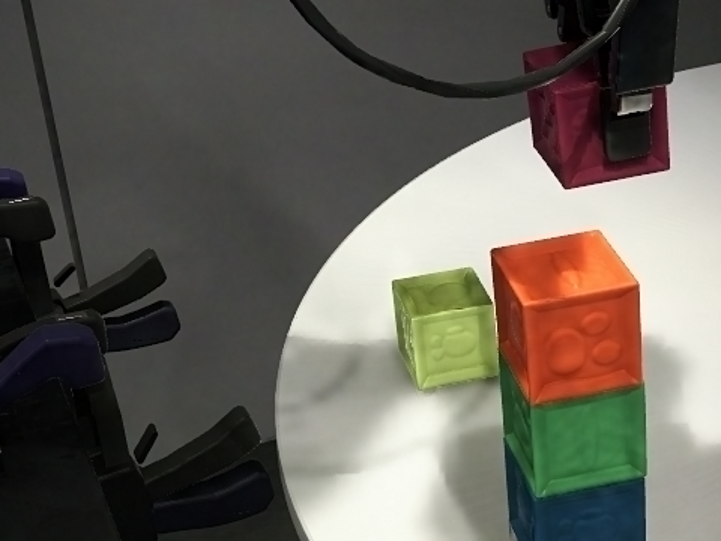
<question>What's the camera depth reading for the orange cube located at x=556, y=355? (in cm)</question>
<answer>~72 centimetres</answer>
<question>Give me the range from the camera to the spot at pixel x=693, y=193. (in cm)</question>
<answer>~125 centimetres</answer>
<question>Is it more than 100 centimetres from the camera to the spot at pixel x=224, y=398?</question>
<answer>yes</answer>
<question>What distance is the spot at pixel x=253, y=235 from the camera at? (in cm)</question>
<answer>~216 centimetres</answer>
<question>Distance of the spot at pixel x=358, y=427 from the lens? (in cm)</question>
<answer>~101 centimetres</answer>
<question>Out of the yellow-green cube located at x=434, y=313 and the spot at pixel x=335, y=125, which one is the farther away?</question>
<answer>the spot at pixel x=335, y=125</answer>
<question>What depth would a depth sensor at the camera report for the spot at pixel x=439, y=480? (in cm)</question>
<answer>~96 centimetres</answer>
